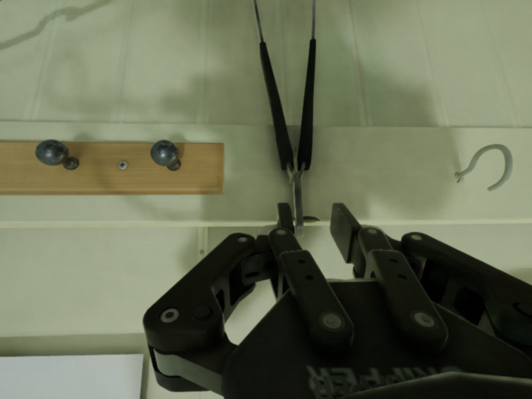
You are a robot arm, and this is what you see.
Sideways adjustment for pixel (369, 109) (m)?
Right: 0.086 metres.
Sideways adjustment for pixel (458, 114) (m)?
Right: 0.185 metres.
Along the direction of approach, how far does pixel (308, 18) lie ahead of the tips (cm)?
Approximately 21.0 centimetres.
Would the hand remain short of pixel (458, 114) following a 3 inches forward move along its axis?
Yep.
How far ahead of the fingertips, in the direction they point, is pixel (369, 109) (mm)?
Approximately 137 millimetres.
